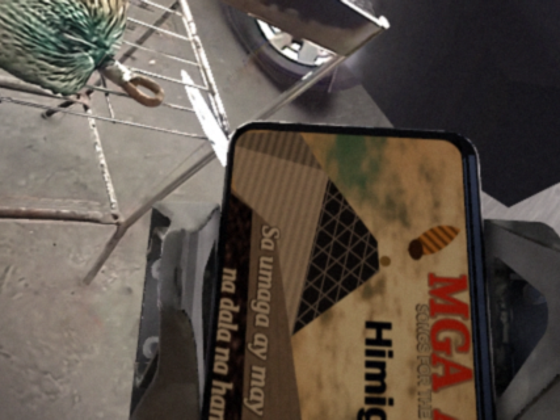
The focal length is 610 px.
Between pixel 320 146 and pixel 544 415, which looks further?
pixel 320 146

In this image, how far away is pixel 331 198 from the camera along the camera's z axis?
6.56 inches

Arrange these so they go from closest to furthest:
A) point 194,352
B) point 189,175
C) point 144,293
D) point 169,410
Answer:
point 194,352, point 169,410, point 144,293, point 189,175

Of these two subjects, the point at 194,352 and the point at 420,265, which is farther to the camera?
the point at 420,265

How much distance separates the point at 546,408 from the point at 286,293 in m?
0.07

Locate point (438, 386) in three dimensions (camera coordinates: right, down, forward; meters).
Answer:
(0.039, 0.043, 0.148)

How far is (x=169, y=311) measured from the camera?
102 millimetres

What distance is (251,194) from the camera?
0.548ft

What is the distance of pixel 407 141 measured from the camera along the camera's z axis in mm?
173

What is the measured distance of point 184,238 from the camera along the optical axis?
103mm

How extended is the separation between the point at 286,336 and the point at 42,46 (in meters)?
0.65

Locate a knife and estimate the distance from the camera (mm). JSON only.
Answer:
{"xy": [219, 143], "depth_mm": 855}

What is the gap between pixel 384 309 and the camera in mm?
155

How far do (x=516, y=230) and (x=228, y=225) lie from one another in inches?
2.90

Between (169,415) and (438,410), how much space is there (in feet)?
0.21

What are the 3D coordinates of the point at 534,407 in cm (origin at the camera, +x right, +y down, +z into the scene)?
(5.4, 4.2, 12.9)

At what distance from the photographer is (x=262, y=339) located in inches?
6.00

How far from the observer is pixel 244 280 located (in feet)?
0.52
